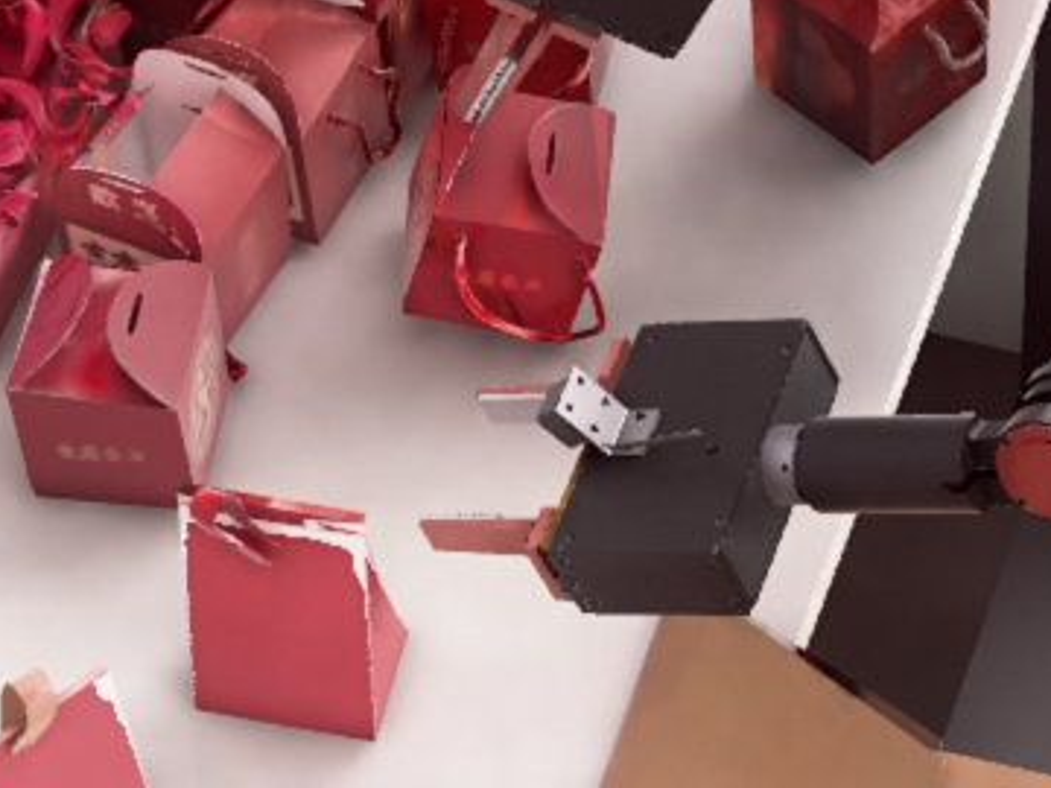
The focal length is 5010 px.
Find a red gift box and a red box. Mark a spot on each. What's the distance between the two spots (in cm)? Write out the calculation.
Red gift box: pixel (515, 234), depth ≈ 254.8 cm
Red box: pixel (91, 401), depth ≈ 249.6 cm
Offset across the image ≈ 22.7 cm
Depth offset = 254.8 - 249.6 = 5.2 cm
Total distance = sqrt(offset across the image^2 + depth offset^2) = sqrt(22.7^2 + 5.2^2) = 23.3 cm
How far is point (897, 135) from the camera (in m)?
2.683
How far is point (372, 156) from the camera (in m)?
2.683
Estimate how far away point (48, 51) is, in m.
2.645
